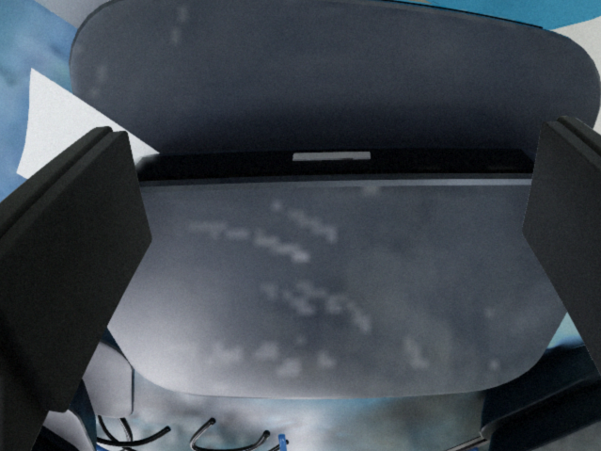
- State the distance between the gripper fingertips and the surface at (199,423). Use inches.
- roughly 12.8 in
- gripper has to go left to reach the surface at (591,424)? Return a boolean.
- false
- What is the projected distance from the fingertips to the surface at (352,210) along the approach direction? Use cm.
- roughly 2.9 cm
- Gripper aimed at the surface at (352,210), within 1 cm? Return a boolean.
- false
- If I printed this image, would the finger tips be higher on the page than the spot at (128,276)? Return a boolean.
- true
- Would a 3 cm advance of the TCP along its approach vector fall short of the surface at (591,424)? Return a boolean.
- true
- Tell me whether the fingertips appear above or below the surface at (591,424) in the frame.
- above
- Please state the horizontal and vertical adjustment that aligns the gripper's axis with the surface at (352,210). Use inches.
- right by 0.2 in and down by 0.9 in
